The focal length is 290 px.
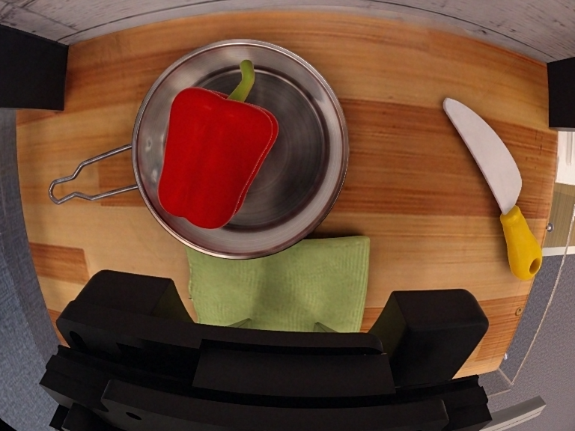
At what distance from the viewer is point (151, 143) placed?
0.13 meters

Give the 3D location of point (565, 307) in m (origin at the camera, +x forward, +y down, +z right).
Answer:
(0.842, 0.419, 1.270)

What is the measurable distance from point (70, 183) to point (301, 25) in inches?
6.74

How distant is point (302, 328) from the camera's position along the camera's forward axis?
159mm

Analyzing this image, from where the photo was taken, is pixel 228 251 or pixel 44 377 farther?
pixel 228 251

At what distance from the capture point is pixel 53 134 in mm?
145

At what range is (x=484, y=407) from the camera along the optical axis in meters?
0.03

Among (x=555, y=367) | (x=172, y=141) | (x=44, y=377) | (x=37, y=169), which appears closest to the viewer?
(x=44, y=377)

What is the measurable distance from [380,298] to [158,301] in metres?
0.15

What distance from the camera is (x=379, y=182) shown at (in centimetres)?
14.9

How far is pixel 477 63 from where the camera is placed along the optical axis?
12.9 cm

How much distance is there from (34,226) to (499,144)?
0.32m

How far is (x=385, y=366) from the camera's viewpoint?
38 millimetres

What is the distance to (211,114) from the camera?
9.7cm

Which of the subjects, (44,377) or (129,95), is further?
(129,95)

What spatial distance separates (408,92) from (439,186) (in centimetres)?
5.5

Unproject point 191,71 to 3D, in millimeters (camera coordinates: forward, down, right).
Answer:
(121, -68, -46)
